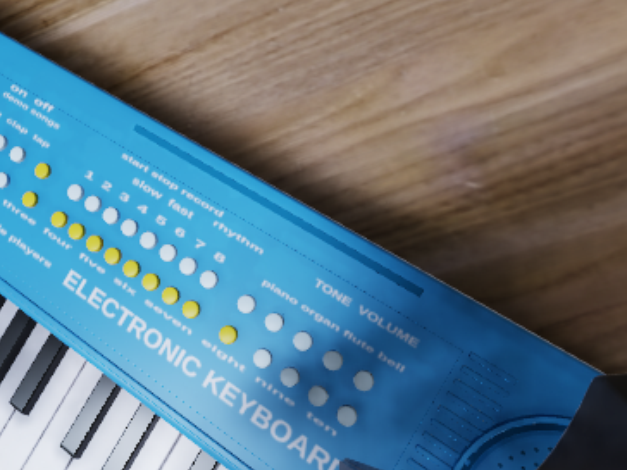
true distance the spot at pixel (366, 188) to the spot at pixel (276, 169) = 0.041 metres
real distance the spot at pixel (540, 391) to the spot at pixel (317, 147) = 0.129 metres
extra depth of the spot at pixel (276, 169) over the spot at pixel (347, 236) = 0.052 metres
